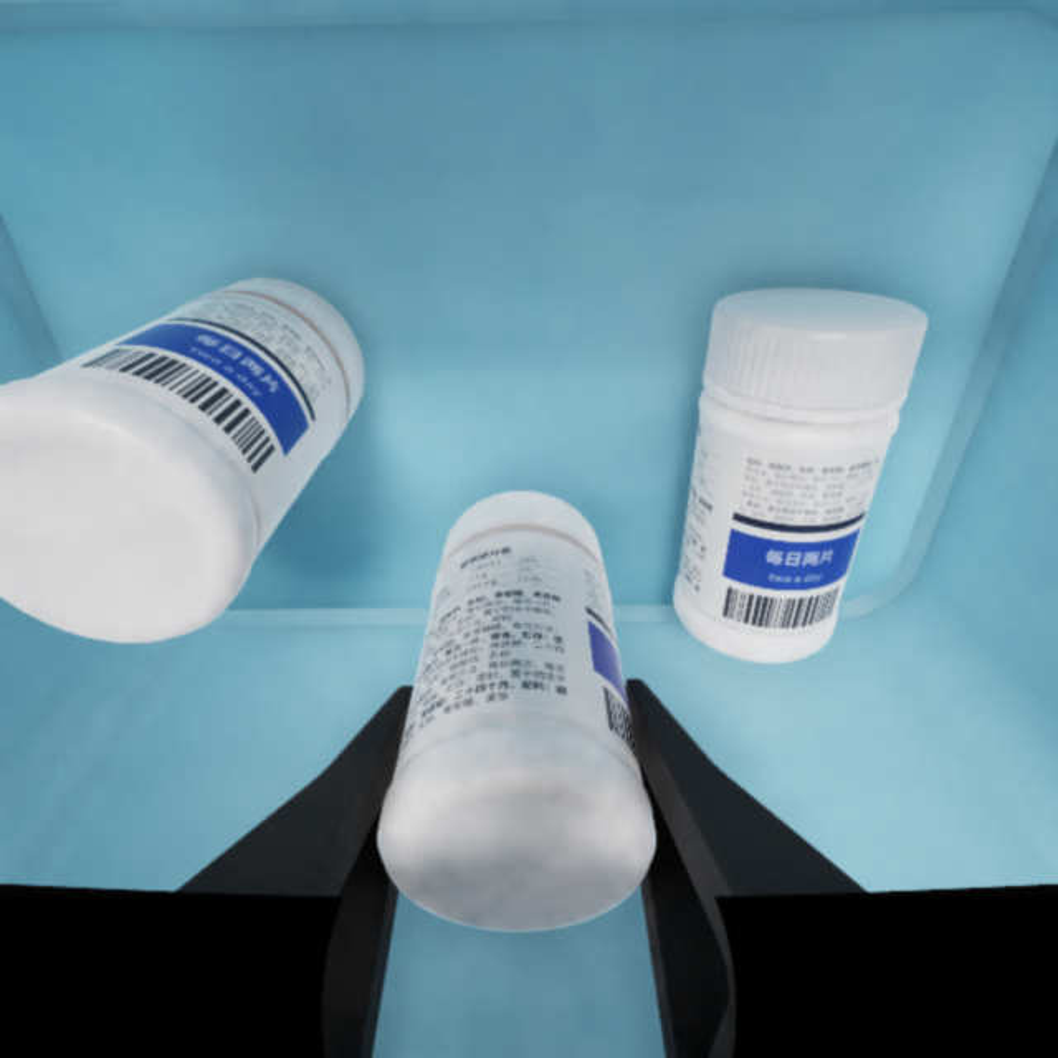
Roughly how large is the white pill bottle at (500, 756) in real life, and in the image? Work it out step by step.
Physical span ≈ 7.9 cm
Endpoints: (459, 537), (534, 930)
Span in the image = √((534 − 459)² + (930 − 537)²) = 400 px
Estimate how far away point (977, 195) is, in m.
0.144
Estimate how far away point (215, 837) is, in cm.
15.1
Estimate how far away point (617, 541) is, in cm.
19.5
